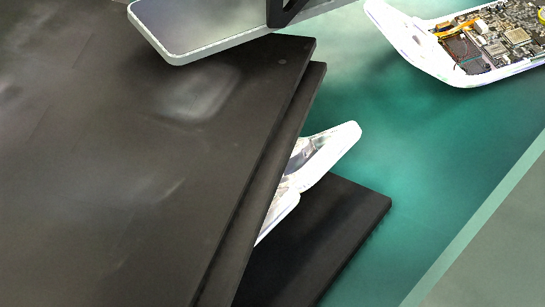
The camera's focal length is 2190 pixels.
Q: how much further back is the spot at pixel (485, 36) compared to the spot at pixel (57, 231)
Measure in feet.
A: 1 ft
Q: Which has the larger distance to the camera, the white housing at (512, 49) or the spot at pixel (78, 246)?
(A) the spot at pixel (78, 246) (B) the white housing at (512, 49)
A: (B) the white housing at (512, 49)
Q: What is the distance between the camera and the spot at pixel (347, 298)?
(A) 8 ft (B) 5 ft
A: (B) 5 ft
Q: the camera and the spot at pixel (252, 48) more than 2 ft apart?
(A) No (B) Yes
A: (B) Yes
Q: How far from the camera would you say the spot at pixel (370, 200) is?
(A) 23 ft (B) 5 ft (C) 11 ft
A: (B) 5 ft
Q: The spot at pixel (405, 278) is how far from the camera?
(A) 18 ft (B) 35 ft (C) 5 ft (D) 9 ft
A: (C) 5 ft
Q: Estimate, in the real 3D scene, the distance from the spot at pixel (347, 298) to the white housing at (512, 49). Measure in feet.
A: 1 ft
